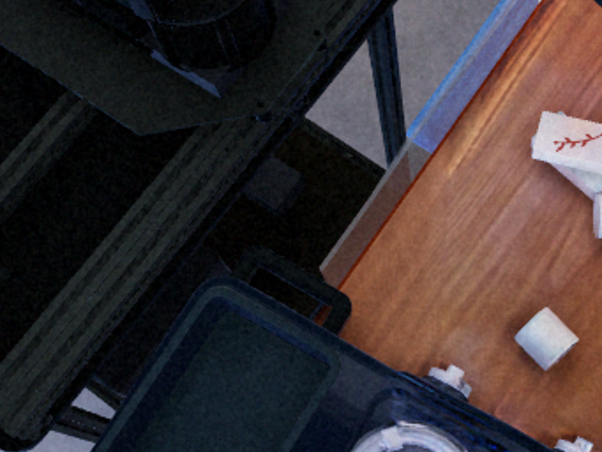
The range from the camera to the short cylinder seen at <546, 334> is 56.5cm.
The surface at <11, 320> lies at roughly 69.3cm from the camera.
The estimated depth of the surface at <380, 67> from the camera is 91.5cm.
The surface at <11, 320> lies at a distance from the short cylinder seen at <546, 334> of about 38.8cm.
